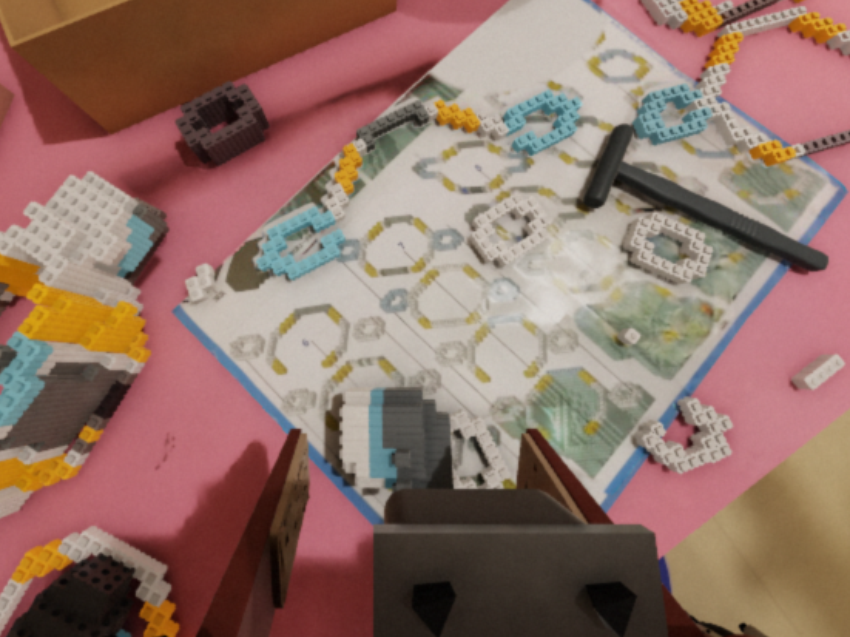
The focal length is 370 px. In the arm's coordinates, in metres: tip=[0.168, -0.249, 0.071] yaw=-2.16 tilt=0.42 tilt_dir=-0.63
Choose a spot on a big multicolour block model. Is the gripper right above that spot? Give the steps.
Big multicolour block model: at (28, 423)
Going straight down, the gripper lands at: (404, 441)
Gap right in the image ≈ -0.145 m
Gap up in the image ≈ 0.010 m
Image right, in the arm's axes = (cos(yaw), sin(yaw)) = (cos(-2.16), sin(-2.16)) = (-0.556, -0.831)
Image up, in the arm's axes = (-sin(yaw), cos(yaw)) = (0.831, -0.556)
Move = gap right × image right + gap up × image up = -0.145 × (-0.556, -0.831) + 0.010 × (0.831, -0.556) = (0.089, 0.115) m
Goal = tip + move = (0.168, -0.249) + (0.089, 0.115) = (0.257, -0.134) m
Distance to move = √(0.089² + 0.115²) = 0.145 m
Lined up (within 0.02 m)? 0.145 ≥ 0.02, so no
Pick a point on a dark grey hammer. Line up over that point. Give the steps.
Dark grey hammer: at (645, 182)
Going straight down, the gripper lands at: (404, 441)
Gap right in the image ≈ 0.131 m
Gap up in the image ≈ 0.125 m
Image right, in the arm's axes = (cos(yaw), sin(yaw)) = (cos(-2.16), sin(-2.16)) = (-0.556, -0.831)
Image up, in the arm's axes = (-sin(yaw), cos(yaw)) = (0.831, -0.556)
Move = gap right × image right + gap up × image up = 0.131 × (-0.556, -0.831) + 0.125 × (0.831, -0.556) = (0.031, -0.178) m
Goal = tip + move = (0.168, -0.249) + (0.031, -0.178) = (0.199, -0.427) m
Distance to move = √(0.031² + (-0.178)²) = 0.181 m
Already lined up (within 0.02 m)? 0.181 ≥ 0.02, so no
